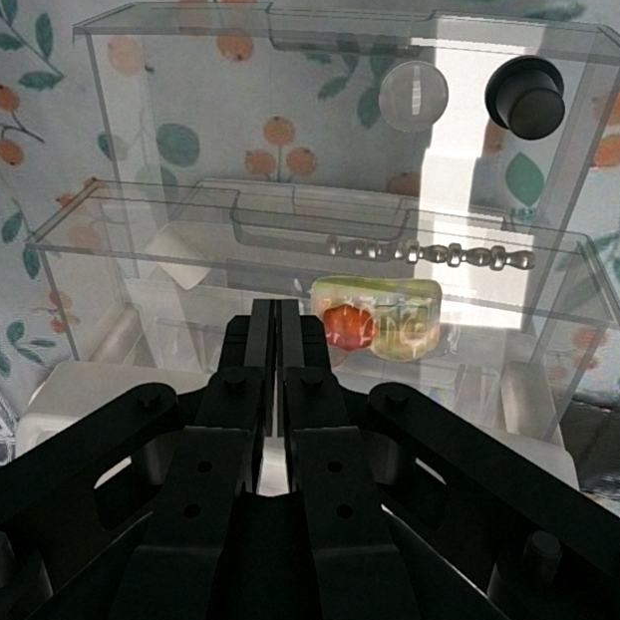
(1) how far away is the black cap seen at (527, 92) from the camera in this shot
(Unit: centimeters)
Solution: ~20 centimeters
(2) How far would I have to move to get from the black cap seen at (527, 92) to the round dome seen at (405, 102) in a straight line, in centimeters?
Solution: ~5 centimeters
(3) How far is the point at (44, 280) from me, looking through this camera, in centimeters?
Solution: ~46 centimeters
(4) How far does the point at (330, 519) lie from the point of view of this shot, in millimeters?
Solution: ~82 millimeters
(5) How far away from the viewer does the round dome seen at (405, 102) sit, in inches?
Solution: ~9 inches
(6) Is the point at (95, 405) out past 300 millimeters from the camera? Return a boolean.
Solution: false
